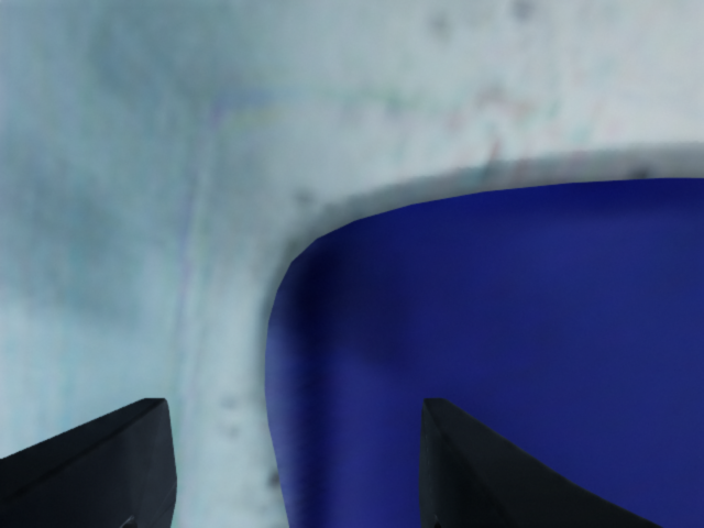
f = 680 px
In this image, is point <669, 407> over 4.7 centimetres away from the camera?
(A) No (B) Yes
B
Work out how far point <429, 484> is from the camera's viewpoint.
(A) 10.5 centimetres (B) 7.4 centimetres
B
quick check: point <310, 506> or point <438, 492> closer to cam?
(A) point <438, 492> (B) point <310, 506>
A
So how far away from us is point <419, 393> in this picture?
(A) 18.3 centimetres (B) 9.6 centimetres
B
From this vantage point, how far off is point <167, 480>?
(A) 5.1 centimetres (B) 8.1 centimetres (C) 13.0 centimetres
B
